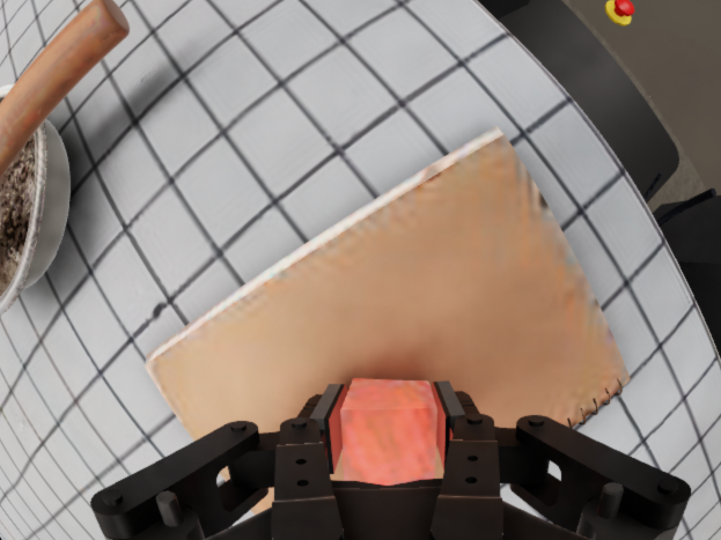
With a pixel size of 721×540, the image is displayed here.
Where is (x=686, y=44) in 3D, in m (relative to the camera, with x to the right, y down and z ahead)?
(1.093, -0.764, 0.758)

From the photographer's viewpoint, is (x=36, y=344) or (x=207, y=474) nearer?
(x=207, y=474)

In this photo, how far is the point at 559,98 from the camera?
163mm

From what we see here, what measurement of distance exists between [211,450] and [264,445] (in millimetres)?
19

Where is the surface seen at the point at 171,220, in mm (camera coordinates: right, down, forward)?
(-100, -25, 181)

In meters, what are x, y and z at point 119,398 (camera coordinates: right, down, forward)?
(-0.149, 0.079, 0.191)

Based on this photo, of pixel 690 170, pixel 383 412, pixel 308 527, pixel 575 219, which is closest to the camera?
pixel 308 527

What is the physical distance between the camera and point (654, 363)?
0.546 feet

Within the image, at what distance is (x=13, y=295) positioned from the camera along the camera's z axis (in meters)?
0.140

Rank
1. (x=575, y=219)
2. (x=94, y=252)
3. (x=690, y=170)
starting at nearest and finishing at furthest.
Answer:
(x=575, y=219), (x=94, y=252), (x=690, y=170)

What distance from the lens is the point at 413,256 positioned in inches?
6.34

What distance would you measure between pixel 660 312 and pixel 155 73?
32.4cm

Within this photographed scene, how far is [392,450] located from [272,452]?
0.174 feet

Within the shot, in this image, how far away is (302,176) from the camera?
0.575 ft

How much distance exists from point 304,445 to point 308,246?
0.099m

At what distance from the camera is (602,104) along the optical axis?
2.223ft

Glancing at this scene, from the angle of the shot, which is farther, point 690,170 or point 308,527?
point 690,170

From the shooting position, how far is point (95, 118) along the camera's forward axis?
7.20 inches

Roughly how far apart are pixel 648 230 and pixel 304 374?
196mm

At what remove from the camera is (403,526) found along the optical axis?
0.062m

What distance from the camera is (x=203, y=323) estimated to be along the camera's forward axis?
0.172 metres

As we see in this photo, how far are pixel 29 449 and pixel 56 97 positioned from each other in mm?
278

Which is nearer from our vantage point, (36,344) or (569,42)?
(36,344)
